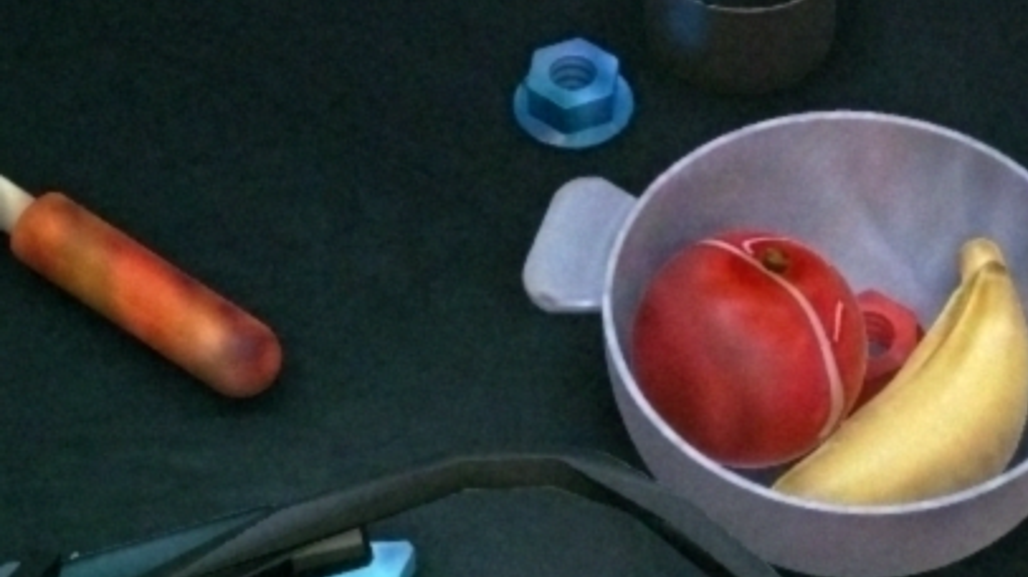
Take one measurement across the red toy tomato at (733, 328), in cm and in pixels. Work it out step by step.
True size ≈ 5.5 cm
Edge pixels: (668, 263), (835, 430)
Size in the image = √((835 − 668)² + (430 − 263)²) = 236 px
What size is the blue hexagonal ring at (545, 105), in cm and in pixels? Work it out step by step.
True size ≈ 3.0 cm
Edge pixels: (529, 74), (627, 123)
Size in the image = √((627 − 529)² + (123 − 74)²) = 110 px
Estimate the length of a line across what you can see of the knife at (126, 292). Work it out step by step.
True size ≈ 1.9 cm
Edge pixels: (110, 318), (153, 253)
Size in the image = √((153 − 110)² + (318 − 253)²) = 78 px
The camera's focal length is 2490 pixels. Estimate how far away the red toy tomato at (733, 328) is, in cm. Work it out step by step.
Distance = focal length × true size ÷ size in the image = 2490 × 5.5 ÷ 236 = 58.0 cm
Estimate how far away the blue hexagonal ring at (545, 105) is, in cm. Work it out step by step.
Distance = focal length × true size ÷ size in the image = 2490 × 3.0 ÷ 110 = 67.9 cm
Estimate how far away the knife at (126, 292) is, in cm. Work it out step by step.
Distance = focal length × true size ÷ size in the image = 2490 × 1.9 ÷ 78 = 60.7 cm
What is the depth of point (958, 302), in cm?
61.4
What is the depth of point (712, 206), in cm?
62.7
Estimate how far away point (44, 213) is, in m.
0.63
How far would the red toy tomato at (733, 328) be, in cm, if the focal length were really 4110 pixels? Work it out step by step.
Distance = focal length × true size ÷ size in the image = 4110 × 5.5 ÷ 236 = 95.8 cm
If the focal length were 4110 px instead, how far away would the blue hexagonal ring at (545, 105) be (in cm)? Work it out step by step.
Distance = focal length × true size ÷ size in the image = 4110 × 3.0 ÷ 110 = 112.1 cm
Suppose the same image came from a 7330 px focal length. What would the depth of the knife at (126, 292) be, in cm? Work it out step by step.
Distance = focal length × true size ÷ size in the image = 7330 × 1.9 ÷ 78 = 178.6 cm
